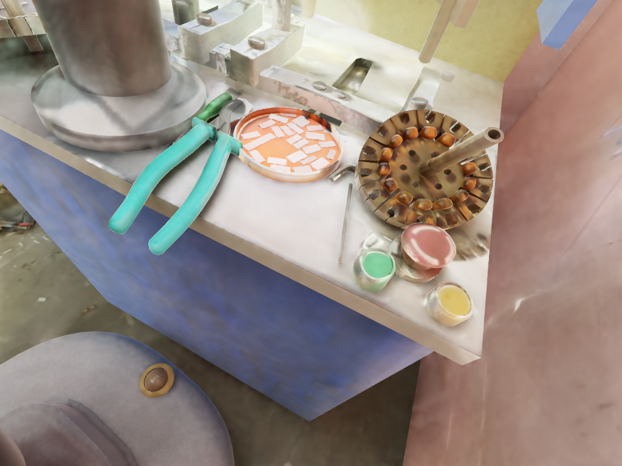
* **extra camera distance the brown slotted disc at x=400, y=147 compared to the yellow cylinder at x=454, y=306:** 5.4 cm
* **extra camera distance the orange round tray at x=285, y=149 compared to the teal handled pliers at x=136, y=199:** 7.7 cm
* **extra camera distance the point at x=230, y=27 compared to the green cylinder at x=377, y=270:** 13.5 cm
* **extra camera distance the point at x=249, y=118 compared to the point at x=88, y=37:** 9.0 cm
